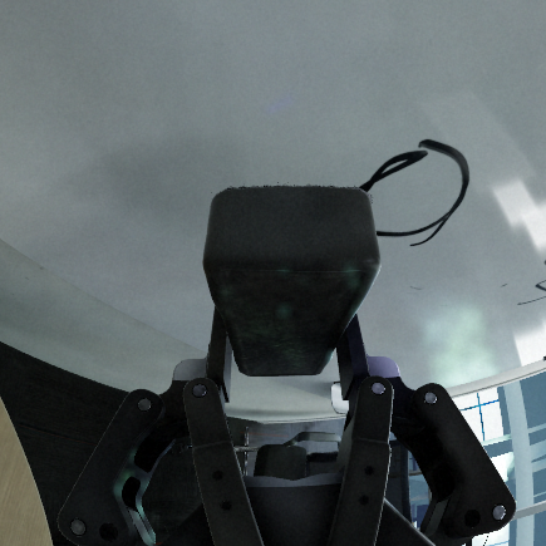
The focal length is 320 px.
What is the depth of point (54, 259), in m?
0.233
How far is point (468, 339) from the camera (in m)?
0.392
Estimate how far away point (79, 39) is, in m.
0.096
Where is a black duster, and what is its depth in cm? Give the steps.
Location: (305, 242)
Endpoints: (207, 280), (375, 280)
Apparent size = 375 - 207 = 168 px
Actual size: about 4.7 cm
Distance from the camera = focal length * actual size / apparent size = 320 * 4.7 / 168 = 9.0 cm
